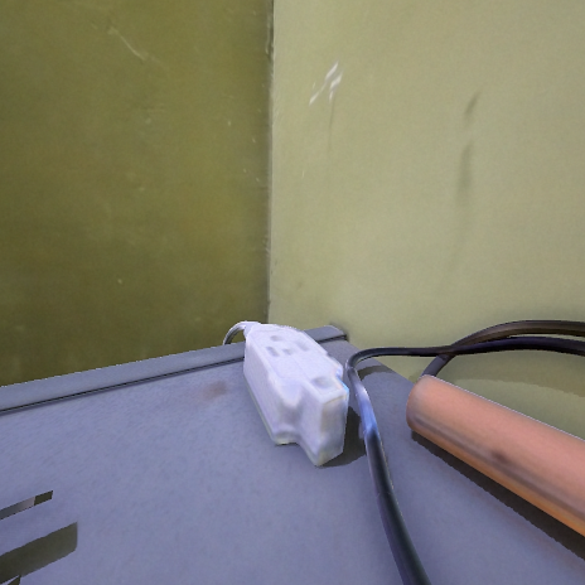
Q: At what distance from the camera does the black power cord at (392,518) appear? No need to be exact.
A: about 4 cm
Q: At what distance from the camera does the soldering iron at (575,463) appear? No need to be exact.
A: about 5 cm
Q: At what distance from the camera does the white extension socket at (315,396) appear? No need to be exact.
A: about 6 cm
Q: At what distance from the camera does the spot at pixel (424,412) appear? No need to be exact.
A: about 7 cm
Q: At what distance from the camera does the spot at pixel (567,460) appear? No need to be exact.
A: about 5 cm
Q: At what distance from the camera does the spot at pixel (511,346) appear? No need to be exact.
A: about 7 cm
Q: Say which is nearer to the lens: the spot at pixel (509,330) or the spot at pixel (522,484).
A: the spot at pixel (522,484)
